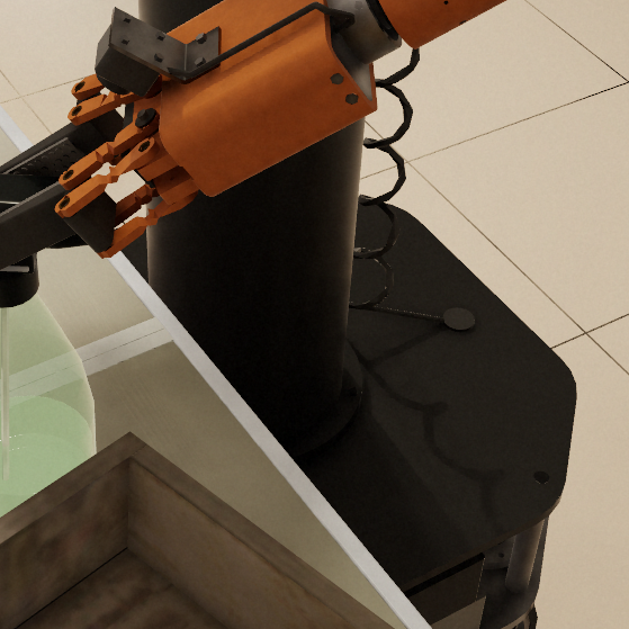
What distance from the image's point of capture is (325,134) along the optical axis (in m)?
0.627

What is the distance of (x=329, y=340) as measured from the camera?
46.36 inches

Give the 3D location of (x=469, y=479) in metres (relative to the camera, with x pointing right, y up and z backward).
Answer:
(0.123, -0.131, -1.218)

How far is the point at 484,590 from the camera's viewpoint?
1313 mm

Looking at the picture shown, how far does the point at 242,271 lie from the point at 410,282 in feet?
1.069

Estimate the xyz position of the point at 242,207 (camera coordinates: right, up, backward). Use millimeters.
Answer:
(-49, 72, -1049)

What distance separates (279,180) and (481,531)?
331mm

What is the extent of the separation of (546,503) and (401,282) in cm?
27.3

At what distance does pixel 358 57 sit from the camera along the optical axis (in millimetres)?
631

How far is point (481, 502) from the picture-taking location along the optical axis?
3.941 feet

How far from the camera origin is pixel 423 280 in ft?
4.551

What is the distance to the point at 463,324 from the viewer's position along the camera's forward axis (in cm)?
134.4

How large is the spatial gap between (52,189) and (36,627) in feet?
0.720

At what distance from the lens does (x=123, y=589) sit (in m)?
0.765

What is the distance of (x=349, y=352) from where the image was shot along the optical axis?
1.298 m

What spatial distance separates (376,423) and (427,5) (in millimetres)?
681

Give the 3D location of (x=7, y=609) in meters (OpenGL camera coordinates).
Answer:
(-0.146, -0.140, -0.726)
